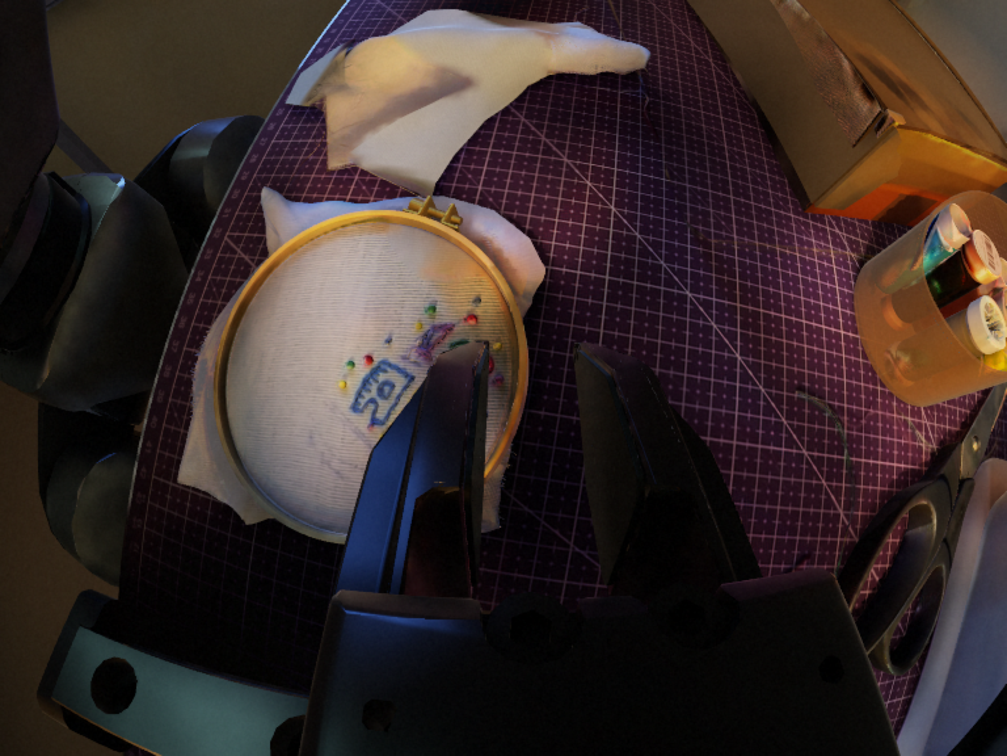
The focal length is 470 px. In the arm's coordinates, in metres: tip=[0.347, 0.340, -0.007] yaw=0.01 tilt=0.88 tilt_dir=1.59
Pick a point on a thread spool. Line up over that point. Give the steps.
Thread spool: pixel (961, 276)
Spot straight below the gripper: (527, 373)
Offset right in the image: about 0.154 m
Offset up in the image: about 0.030 m
Image right, in the arm's axes = (cos(yaw), sin(yaw)) = (cos(0.01), sin(0.01)) = (1.000, 0.010)
Image up, in the arm's axes = (-sin(yaw), cos(yaw)) = (-0.010, 1.000)
Move = offset right * image right + offset up * image up = 0.154 * (1.000, 0.010) + 0.030 * (-0.010, 1.000) = (0.154, 0.032) m
New position = tip + move = (0.347, 0.340) + (0.154, 0.032) = (0.501, 0.372) m
Distance to move = sqrt(0.154^2 + 0.032^2) = 0.157 m
Lined up already (within 0.02 m)? 0.157 >= 0.02, so no
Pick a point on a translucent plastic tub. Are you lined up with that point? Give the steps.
Translucent plastic tub: pixel (888, 326)
Spot straight below the gripper: (527, 373)
Offset right in the image: about 0.135 m
Offset up in the image: about 0.021 m
Image right, in the arm's axes = (cos(yaw), sin(yaw)) = (cos(0.01), sin(0.01)) = (1.000, 0.010)
Image up, in the arm's axes = (-sin(yaw), cos(yaw)) = (-0.010, 1.000)
Move = offset right * image right + offset up * image up = 0.135 * (1.000, 0.010) + 0.021 * (-0.010, 1.000) = (0.135, 0.022) m
New position = tip + move = (0.347, 0.340) + (0.135, 0.022) = (0.482, 0.362) m
Distance to move = sqrt(0.135^2 + 0.022^2) = 0.137 m
Lined up (within 0.02 m)? 0.137 >= 0.02, so no
